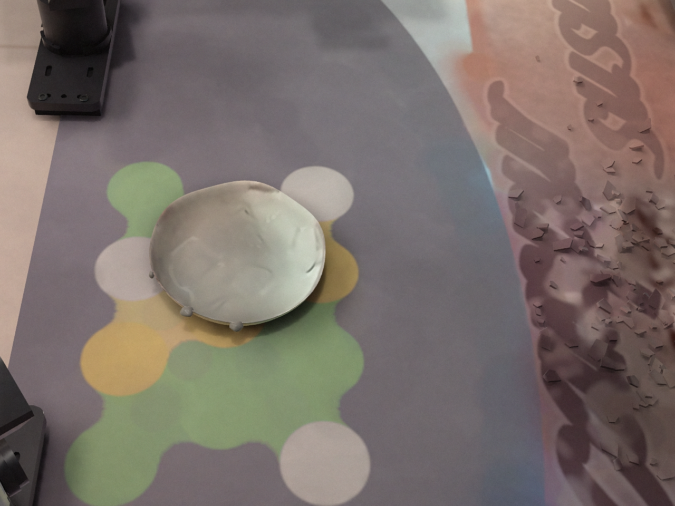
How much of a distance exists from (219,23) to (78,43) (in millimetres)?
163

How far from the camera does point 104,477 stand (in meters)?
0.665

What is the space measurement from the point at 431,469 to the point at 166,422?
208mm

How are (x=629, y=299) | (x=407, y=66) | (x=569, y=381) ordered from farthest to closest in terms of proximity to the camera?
(x=407, y=66)
(x=629, y=299)
(x=569, y=381)

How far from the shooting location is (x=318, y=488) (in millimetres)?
673

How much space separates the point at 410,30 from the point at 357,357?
0.427 metres

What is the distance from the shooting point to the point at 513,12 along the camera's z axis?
1.036 meters

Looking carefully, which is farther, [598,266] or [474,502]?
[598,266]

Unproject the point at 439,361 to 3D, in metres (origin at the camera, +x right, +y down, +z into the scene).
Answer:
(0.085, 0.091, 0.748)

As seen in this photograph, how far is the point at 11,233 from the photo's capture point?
794 mm

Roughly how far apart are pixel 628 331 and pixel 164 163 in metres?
0.450

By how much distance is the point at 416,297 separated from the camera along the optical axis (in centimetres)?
78.5

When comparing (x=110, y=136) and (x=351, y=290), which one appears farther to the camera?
(x=110, y=136)

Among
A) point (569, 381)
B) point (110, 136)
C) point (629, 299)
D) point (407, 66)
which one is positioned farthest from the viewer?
point (407, 66)

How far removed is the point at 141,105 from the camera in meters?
0.900

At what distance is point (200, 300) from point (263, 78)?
29.0 centimetres

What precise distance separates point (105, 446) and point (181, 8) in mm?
522

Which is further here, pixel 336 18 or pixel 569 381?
pixel 336 18

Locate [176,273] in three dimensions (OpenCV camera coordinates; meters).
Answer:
(-0.138, 0.018, 0.773)

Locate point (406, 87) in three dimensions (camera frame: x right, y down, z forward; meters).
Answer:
(0.073, -0.174, 0.946)

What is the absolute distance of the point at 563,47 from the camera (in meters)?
1.005

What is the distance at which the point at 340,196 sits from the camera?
848 millimetres

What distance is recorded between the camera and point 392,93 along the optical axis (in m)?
0.938
